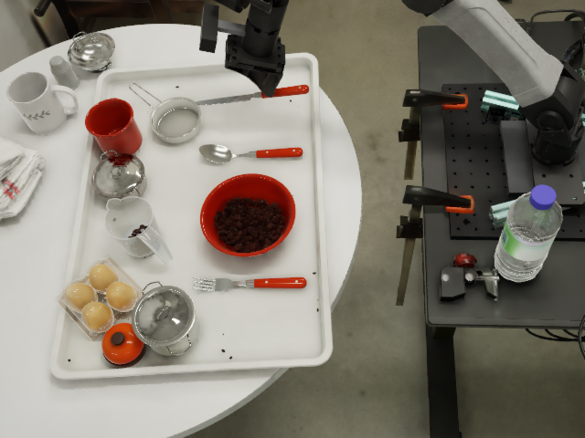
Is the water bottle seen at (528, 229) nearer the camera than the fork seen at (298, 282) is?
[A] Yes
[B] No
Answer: [A] Yes
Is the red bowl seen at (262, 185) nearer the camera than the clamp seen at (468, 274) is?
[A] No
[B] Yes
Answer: [A] No
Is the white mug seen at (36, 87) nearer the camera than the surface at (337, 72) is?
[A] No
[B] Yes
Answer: [B] Yes
